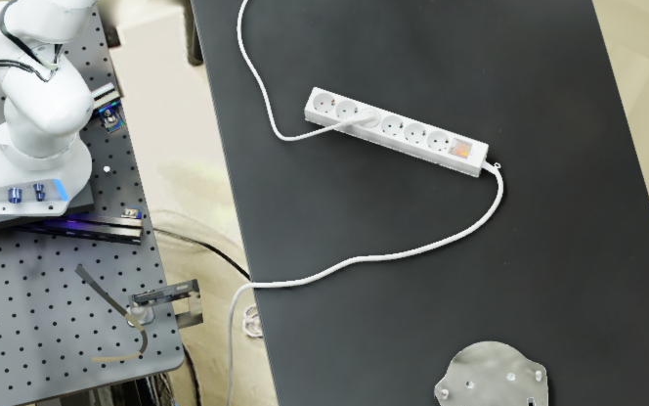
1. What distance is the mounting plate located at x=511, y=386 from the camera at?
[1] 7.84 m [2] 4.38 m
2
2. How much is the distance from the white power strip cable located at x=497, y=177 to the mounting plate located at x=511, y=386?
[1] 0.39 m [2] 0.24 m
1
3. For the log: distance between the spot at pixel x=584, y=74 and the spot at pixel x=468, y=360?
[1] 0.59 m [2] 0.13 m [3] 0.28 m
1
